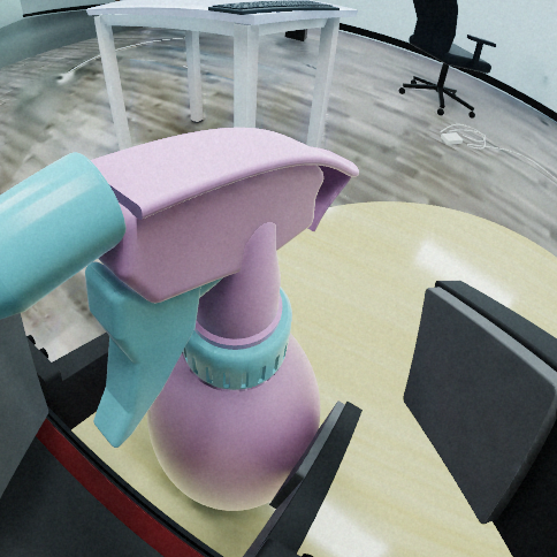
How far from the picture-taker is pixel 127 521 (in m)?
0.060

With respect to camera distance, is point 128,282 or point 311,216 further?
point 311,216

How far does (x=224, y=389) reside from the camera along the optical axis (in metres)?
0.088

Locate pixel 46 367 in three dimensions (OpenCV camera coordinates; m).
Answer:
(-0.067, 0.026, 0.088)

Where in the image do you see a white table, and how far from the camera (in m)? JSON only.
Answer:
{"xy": [157, 14], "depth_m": 0.924}

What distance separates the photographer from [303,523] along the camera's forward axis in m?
0.080

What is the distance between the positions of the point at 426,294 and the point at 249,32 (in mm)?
999

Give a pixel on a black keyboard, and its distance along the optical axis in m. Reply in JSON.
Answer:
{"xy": [227, 8], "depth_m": 0.762}

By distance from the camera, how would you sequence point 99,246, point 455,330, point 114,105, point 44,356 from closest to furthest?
point 99,246 → point 455,330 → point 44,356 → point 114,105

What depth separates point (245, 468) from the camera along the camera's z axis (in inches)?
4.12

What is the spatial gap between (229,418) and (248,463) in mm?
23

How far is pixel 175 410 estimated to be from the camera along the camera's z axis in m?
0.099

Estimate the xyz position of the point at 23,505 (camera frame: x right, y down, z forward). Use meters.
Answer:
(-0.052, 0.049, 0.052)

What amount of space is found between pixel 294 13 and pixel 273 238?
110.8 cm

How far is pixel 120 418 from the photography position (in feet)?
0.208

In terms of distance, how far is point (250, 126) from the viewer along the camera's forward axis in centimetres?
106.8

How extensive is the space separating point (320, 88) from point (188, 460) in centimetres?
148.2

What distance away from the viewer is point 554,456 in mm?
35

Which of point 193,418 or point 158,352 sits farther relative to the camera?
point 193,418
